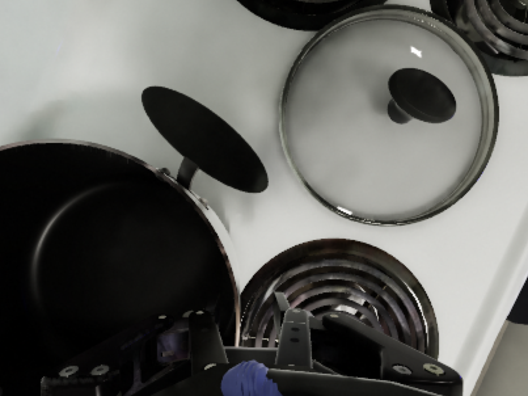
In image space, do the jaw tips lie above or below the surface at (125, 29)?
below
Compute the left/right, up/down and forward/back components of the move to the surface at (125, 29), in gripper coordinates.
13.1 cm left; 26.7 cm up; 9.2 cm forward
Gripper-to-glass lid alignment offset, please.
13.0 cm right; 16.6 cm up
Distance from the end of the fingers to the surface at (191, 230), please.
10.8 cm
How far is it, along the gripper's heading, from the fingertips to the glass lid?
6.4 cm
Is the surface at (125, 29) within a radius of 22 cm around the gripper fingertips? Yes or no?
no
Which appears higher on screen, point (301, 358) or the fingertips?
the fingertips
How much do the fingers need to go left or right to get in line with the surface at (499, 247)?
28.3 cm right
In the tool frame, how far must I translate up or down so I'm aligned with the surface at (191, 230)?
5.1 cm up
